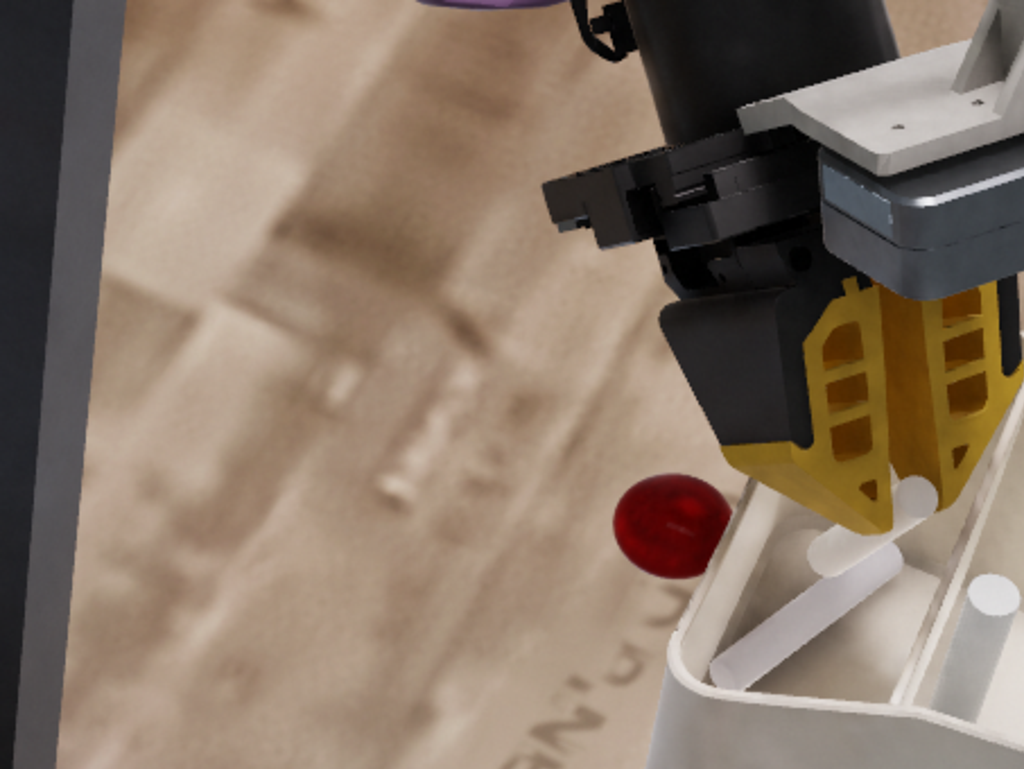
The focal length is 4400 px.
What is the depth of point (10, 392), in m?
1.496
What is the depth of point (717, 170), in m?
0.959
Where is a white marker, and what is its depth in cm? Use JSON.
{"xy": [1000, 605], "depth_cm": 97.7}
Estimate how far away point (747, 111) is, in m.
0.962
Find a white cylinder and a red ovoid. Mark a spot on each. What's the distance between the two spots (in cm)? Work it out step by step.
White cylinder: at (912, 496), depth ~ 100.1 cm
Red ovoid: at (658, 530), depth ~ 104.7 cm
Gap across the image ~ 5.9 cm
Depth gap = 104.7 - 100.1 = 4.6 cm
Distance = sqrt(gap across the image**2 + depth gap**2) = sqrt(5.9**2 + 4.6**2) = 7.5 cm
